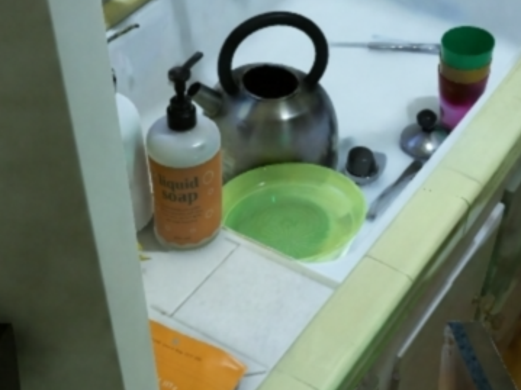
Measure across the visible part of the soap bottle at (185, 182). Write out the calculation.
Real span ≈ 6.4 cm
Opposite edges: (152, 184), (222, 180)
Span in pixels = sqrt((222 - 152)^2 + (184 - 180)^2) = 70 px
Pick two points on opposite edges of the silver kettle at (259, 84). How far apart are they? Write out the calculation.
Real span ≈ 18.1 cm
Opposite edges: (250, 17), (271, 165)
Span in pixels = sqrt((271 - 250)^2 + (165 - 17)^2) = 149 px
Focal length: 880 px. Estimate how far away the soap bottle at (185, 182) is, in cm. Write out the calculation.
Distance from the camera = focal length * real span / span in pixels = 880 * 6.4 / 70 = 80.5 cm
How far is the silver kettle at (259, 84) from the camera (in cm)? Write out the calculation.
Distance from the camera = focal length * real span / span in pixels = 880 * 18.1 / 149 = 106.9 cm
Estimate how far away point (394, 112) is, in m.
1.292
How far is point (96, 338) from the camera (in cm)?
17.6
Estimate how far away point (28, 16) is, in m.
0.123
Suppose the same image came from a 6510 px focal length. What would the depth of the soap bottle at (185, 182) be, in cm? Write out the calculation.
Distance from the camera = focal length * real span / span in pixels = 6510 * 6.4 / 70 = 595.2 cm
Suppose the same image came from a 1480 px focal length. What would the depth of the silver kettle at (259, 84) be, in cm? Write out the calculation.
Distance from the camera = focal length * real span / span in pixels = 1480 * 18.1 / 149 = 179.8 cm
